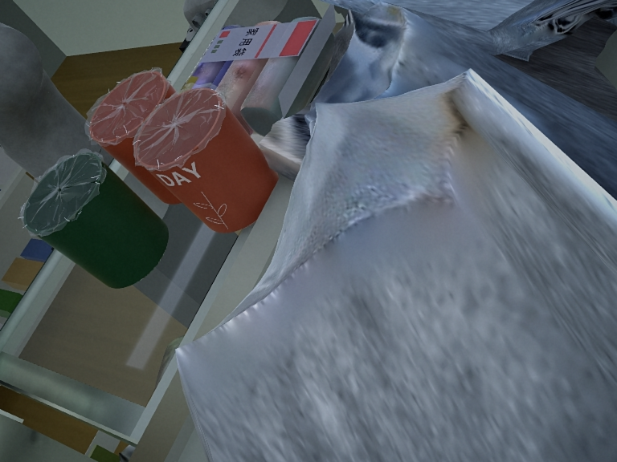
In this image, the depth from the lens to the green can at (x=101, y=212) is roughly 537 mm.
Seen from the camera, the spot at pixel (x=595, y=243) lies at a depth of 265 mm.
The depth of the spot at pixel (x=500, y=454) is 233 mm.
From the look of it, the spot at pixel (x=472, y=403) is 245 mm from the camera.
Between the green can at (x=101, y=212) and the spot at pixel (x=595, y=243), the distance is 378 mm.
